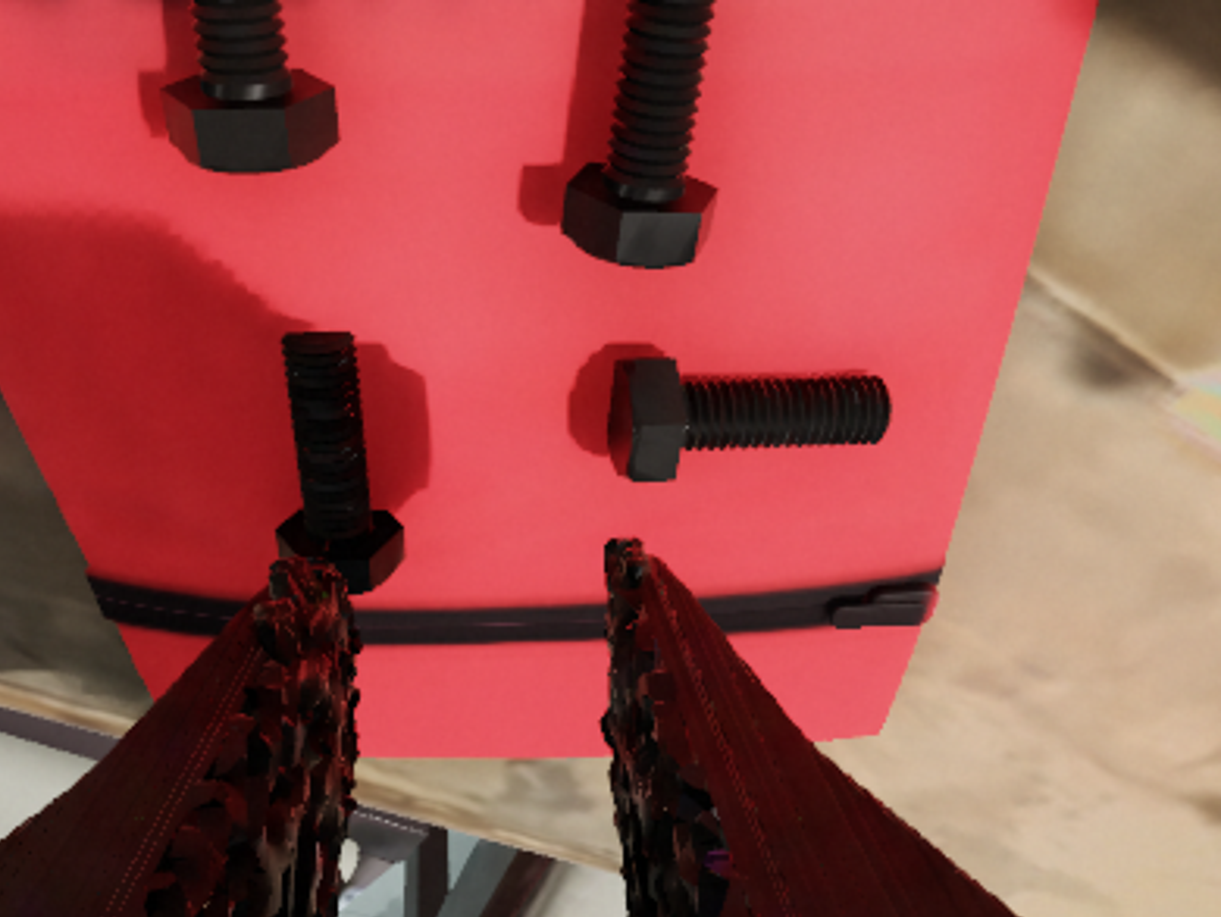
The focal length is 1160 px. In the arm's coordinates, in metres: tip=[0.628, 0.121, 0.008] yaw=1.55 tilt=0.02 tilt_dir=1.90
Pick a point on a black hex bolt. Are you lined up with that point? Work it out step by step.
Black hex bolt: pixel (643, 449)
Where the gripper would land: (474, 388)
Gap right in the picture ≈ 0.017 m
Gap up in the picture ≈ -0.001 m
Picture right, in the arm's axes = (cos(yaw), sin(yaw)) = (cos(1.55), sin(1.55)) = (0.021, 1.000)
Picture up, in the arm's axes = (-sin(yaw), cos(yaw)) = (-1.000, 0.021)
Move = gap right × picture right + gap up × picture up = 0.017 × (0.021, 1.000) + (-0.001) × (-1.000, 0.021) = (0.001, 0.017) m
Goal = tip + move = (0.628, 0.121) + (0.001, 0.017) = (0.629, 0.138) m
Length of the move = √(0.001² + 0.017²) = 0.017 m
Lined up (within 0.02 m)? 0.017 < 0.02, so yes
